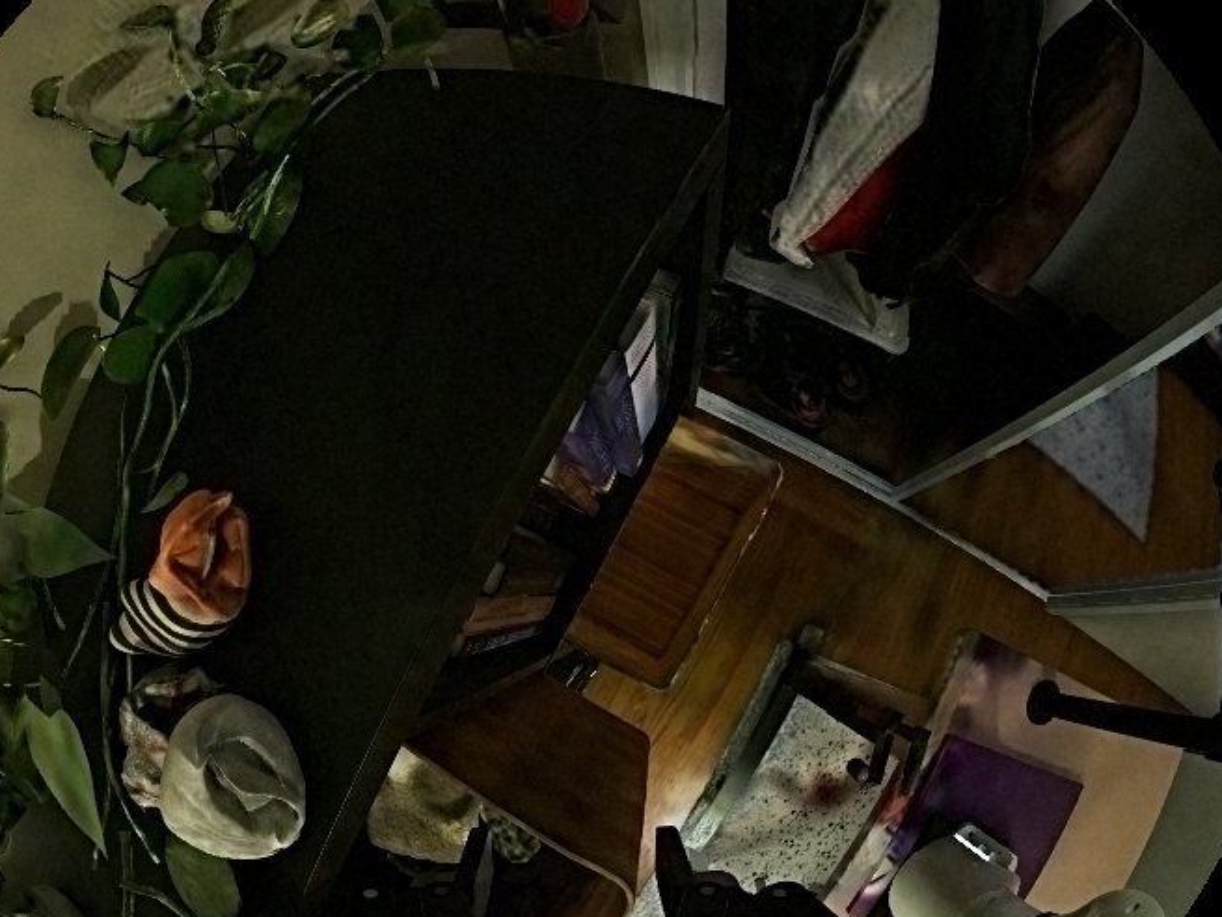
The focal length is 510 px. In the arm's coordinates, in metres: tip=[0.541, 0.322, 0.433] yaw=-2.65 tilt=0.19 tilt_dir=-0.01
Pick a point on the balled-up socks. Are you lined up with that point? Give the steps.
Balled-up socks: at (254, 802)
Spot straight below the gripper: (633, 676)
Error right in the picture ≈ -0.142 m
Error up in the picture ≈ -0.008 m
Picture right, in the arm's axes = (cos(yaw), sin(yaw)) = (cos(-2.65), sin(-2.65)) = (-0.882, -0.472)
Picture up, in the arm's axes = (-sin(yaw), cos(yaw)) = (0.472, -0.882)
Move = error right · picture right + error up · picture up = -0.142 · (-0.882, -0.472) + (-0.008) · (0.472, -0.882) = (0.121, 0.074) m
Goal = tip + move = (0.541, 0.322) + (0.121, 0.074) = (0.662, 0.396) m
Length of the move = √(0.121² + 0.074²) = 0.142 m
Lined up (within 0.02 m)? 0.142 ≥ 0.02, so no
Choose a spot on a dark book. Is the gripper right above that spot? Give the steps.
Dark book: at (664, 293)
Spot straight below the gripper: (633, 676)
Error right in the picture ≈ 0.042 m
Error up in the picture ≈ 0.310 m
Picture right, in the arm's axes = (cos(yaw), sin(yaw)) = (cos(-2.65), sin(-2.65)) = (-0.882, -0.472)
Picture up, in the arm's axes = (-sin(yaw), cos(yaw)) = (0.472, -0.882)
Move = error right · picture right + error up · picture up = 0.042 · (-0.882, -0.472) + 0.310 · (0.472, -0.882) = (0.109, -0.293) m
Goal = tip + move = (0.541, 0.322) + (0.109, -0.293) = (0.650, 0.029) m
Length of the move = √(0.109² + (-0.293)²) = 0.313 m
Lined up (within 0.02 m)? 0.313 ≥ 0.02, so no
